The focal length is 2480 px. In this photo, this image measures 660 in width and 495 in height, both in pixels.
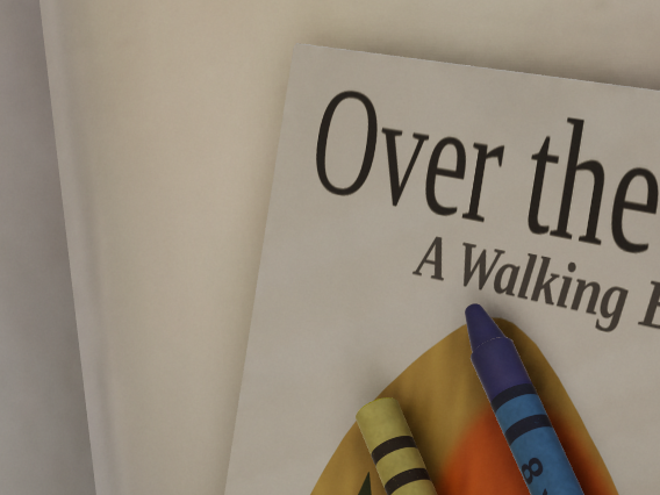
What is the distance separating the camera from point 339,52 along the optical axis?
0.456 metres

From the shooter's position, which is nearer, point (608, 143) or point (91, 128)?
point (608, 143)

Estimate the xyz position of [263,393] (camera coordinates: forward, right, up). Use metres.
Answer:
(0.465, -0.013, -0.027)

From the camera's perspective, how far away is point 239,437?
0.468m

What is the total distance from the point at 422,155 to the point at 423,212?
10mm

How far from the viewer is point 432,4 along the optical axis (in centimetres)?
46.1

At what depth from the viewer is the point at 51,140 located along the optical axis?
545mm

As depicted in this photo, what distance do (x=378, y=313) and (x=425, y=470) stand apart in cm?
3.2

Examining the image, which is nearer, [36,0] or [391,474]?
[391,474]

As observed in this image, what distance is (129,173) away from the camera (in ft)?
1.722

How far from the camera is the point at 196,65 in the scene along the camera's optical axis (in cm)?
51.1

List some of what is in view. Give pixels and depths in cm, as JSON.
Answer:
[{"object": "blue crayon", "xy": [535, 436], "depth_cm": 40.4}, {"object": "yellow crayon", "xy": [378, 424], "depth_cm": 43.1}]

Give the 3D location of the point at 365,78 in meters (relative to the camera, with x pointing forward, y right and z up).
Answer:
(0.450, 0.006, 0.031)

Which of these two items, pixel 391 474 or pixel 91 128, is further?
pixel 91 128

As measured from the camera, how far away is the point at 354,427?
0.446 m

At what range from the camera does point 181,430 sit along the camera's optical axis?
50.6cm

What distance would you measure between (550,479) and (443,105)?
7.3 centimetres

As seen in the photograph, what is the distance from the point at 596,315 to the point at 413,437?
1.78 inches
